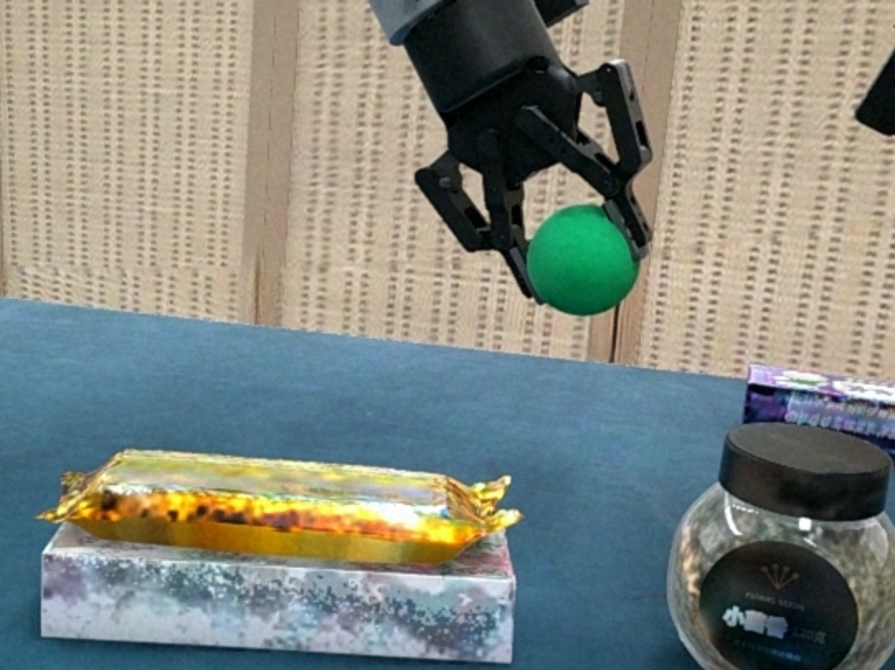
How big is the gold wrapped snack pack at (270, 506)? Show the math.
Real size ≈ 19.6 cm
Edge pixels: (62, 491), (508, 525)
Apparent size = √((508 − 62)² + (525 − 491)²) = 447 px
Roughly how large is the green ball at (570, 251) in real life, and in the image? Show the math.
Real size ≈ 6.2 cm
Edge pixels: (548, 218), (610, 309)
Apparent size = √((610 − 548)² + (309 − 218)²) = 110 px
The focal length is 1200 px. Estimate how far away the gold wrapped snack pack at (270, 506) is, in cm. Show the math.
Distance from the camera = focal length × real size / apparent size = 1200 × 19.6 / 447 = 52.6 cm
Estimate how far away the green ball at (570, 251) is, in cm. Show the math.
Distance from the camera = focal length × real size / apparent size = 1200 × 6.2 / 110 = 67.6 cm
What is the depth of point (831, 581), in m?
0.461
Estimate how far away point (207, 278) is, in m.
1.729
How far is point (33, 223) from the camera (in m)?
1.815
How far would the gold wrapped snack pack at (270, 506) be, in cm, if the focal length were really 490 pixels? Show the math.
Distance from the camera = focal length × real size / apparent size = 490 × 19.6 / 447 = 21.5 cm
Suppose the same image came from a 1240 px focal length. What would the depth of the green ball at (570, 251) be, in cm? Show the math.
Distance from the camera = focal length × real size / apparent size = 1240 × 6.2 / 110 = 69.9 cm
